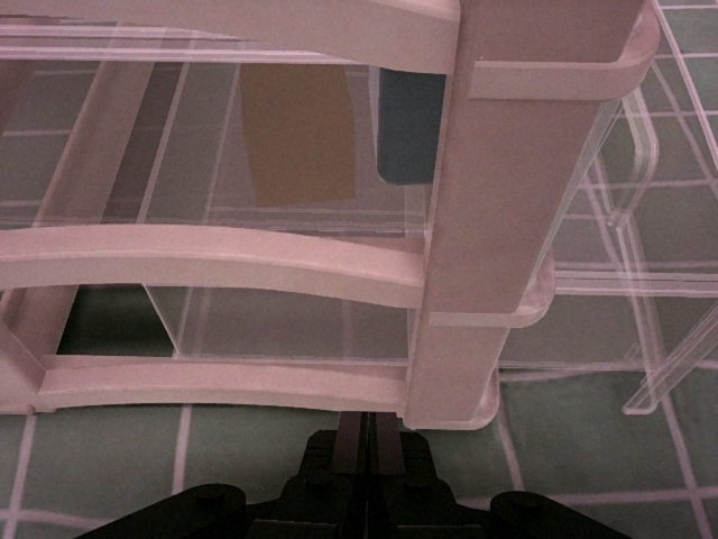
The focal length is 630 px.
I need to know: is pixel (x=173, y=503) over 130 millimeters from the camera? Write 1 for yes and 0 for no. 0
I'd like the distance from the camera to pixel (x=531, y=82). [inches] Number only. 3.3
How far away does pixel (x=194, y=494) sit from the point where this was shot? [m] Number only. 0.105
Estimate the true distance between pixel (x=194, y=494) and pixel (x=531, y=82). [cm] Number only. 8.3
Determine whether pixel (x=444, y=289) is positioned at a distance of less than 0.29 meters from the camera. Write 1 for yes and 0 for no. 1
